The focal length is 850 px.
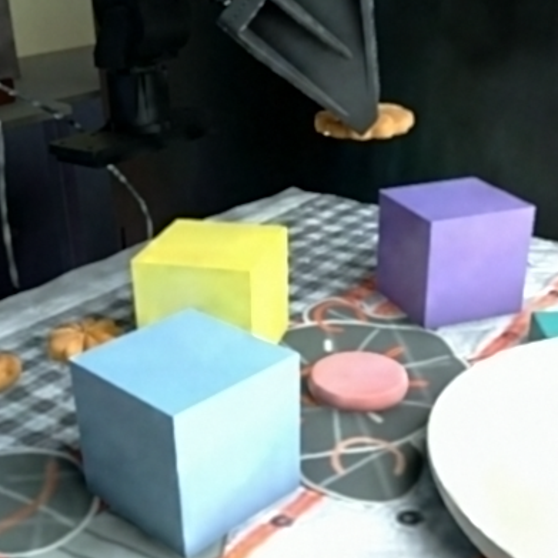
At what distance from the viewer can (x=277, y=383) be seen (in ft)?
0.99

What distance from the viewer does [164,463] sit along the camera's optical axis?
0.28 m

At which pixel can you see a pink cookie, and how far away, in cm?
(338, 384), 38.5 cm

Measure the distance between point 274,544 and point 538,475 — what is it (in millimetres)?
109

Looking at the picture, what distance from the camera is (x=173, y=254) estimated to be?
1.331 feet

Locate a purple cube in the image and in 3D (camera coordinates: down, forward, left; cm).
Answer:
(431,233), at (-2.2, 43.5, -7.6)

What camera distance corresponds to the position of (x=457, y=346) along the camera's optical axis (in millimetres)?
440

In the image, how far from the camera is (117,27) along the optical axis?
2.674ft

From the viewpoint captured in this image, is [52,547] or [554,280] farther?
[554,280]

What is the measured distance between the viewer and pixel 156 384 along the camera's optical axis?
28.6cm

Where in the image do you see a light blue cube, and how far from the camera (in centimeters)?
[200, 447], 28.0 centimeters

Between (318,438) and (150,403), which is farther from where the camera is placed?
(318,438)

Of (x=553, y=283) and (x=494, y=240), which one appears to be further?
(x=553, y=283)

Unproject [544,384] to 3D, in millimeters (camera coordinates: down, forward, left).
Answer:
(48, 384, -118)

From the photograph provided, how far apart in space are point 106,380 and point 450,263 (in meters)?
0.22

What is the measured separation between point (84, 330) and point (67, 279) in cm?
10.6

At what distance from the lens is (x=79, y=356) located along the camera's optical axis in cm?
30.7

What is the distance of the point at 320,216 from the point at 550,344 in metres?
0.27

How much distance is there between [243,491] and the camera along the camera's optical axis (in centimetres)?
30.3

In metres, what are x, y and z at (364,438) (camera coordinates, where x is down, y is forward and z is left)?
(0.068, 0.361, -0.037)
